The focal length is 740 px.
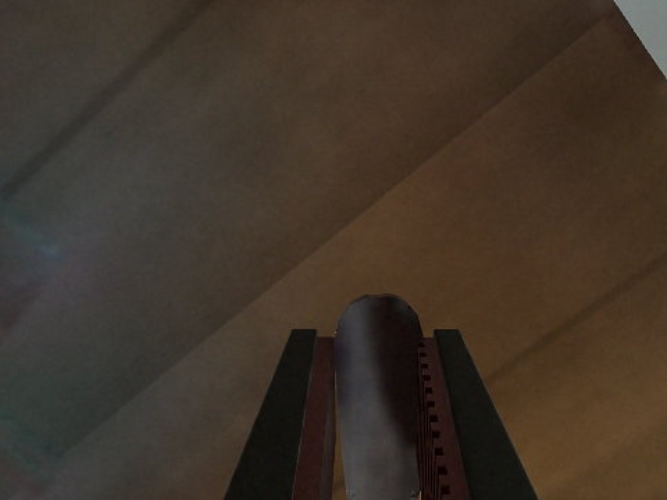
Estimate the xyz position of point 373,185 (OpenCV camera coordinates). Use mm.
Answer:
(16, -26, 296)

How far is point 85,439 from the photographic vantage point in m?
0.349

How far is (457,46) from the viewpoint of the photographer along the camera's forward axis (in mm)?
273

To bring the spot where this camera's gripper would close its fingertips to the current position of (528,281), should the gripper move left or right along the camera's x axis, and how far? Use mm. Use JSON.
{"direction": "right", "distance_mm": 76}

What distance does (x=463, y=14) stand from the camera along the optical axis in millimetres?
269

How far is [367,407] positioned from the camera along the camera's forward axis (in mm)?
128

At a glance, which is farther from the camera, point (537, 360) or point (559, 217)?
point (537, 360)

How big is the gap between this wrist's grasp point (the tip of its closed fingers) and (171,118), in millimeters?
187

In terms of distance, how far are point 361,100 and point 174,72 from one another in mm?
71

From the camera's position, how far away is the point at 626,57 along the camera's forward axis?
0.900 feet

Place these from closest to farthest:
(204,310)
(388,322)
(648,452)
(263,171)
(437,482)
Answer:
(437,482), (388,322), (263,171), (204,310), (648,452)

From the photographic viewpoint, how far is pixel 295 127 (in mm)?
287

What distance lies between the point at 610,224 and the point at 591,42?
76mm

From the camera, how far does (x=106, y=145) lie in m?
0.290

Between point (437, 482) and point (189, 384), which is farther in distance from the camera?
point (189, 384)

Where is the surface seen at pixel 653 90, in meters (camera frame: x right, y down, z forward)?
(0.123, -0.061, 0.279)

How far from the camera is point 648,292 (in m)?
0.315

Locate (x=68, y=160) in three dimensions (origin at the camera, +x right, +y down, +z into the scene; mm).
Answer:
(-103, -35, 293)

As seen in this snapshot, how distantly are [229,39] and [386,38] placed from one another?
0.058 meters

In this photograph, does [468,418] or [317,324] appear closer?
[468,418]

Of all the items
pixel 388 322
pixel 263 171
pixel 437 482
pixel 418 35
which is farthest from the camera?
pixel 263 171

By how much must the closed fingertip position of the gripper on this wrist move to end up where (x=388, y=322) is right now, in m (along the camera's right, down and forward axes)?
(0.002, -0.014, -0.006)

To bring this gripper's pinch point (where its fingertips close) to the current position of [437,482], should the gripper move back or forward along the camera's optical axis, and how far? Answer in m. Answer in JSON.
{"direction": "back", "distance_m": 0.038}

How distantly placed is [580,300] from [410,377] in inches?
8.31

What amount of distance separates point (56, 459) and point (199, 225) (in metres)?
0.141

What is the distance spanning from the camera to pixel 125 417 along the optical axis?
0.343 metres

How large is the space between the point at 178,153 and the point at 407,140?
9.0 centimetres
